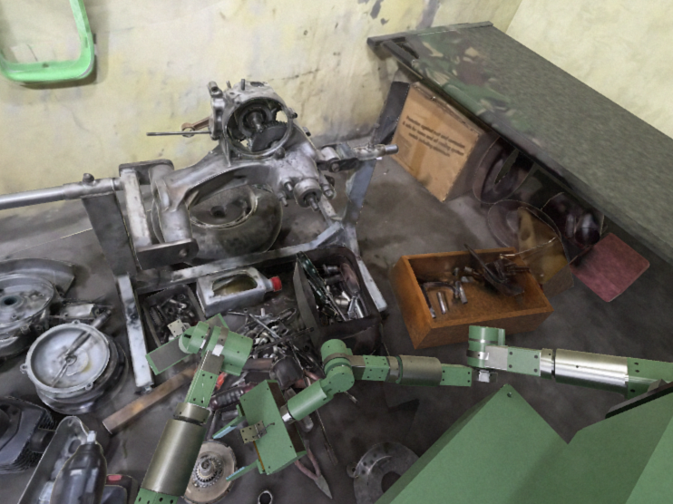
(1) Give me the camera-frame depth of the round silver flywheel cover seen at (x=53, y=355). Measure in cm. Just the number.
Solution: 85.3
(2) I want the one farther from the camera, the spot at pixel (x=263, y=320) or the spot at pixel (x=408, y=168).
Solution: spot at pixel (x=408, y=168)
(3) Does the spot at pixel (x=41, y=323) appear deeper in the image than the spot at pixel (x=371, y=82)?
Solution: no
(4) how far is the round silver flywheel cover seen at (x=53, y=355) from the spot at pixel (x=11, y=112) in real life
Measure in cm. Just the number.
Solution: 55.8
